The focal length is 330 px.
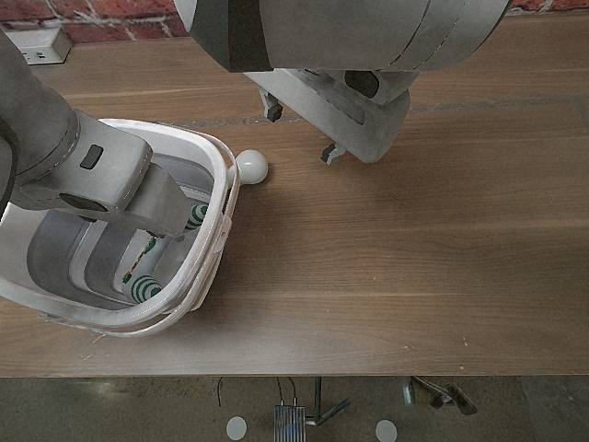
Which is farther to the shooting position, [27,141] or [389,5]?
[27,141]

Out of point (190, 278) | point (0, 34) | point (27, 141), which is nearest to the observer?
point (0, 34)

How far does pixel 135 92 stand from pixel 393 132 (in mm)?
631

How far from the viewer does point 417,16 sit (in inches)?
6.04

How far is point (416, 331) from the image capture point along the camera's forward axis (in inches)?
18.57

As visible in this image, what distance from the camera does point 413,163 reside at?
596mm

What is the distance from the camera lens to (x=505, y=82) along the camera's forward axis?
2.194ft

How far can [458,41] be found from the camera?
0.172 metres

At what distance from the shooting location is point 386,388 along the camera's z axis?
1.206m

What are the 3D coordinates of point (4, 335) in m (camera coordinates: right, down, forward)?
(-0.446, 0.176, 0.504)

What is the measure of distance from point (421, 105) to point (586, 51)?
0.387 m

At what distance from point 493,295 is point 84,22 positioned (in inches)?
39.72

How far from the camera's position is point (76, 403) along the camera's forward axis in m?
1.244

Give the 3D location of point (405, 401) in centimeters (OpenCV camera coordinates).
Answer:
(40.1, 65.0, 118.5)

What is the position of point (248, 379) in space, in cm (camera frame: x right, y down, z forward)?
(-17.3, 60.3, 124.5)

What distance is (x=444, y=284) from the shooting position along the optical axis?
1.633ft

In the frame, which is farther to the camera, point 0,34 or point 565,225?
point 565,225

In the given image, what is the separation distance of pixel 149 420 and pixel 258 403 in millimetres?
403

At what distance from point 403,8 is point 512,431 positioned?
1.454 meters

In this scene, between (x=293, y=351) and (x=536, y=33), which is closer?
(x=293, y=351)

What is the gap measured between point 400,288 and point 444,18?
0.406 m

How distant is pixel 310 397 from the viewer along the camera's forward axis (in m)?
1.208

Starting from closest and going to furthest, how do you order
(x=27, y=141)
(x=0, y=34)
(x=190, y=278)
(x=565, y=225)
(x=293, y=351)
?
(x=0, y=34)
(x=27, y=141)
(x=190, y=278)
(x=293, y=351)
(x=565, y=225)
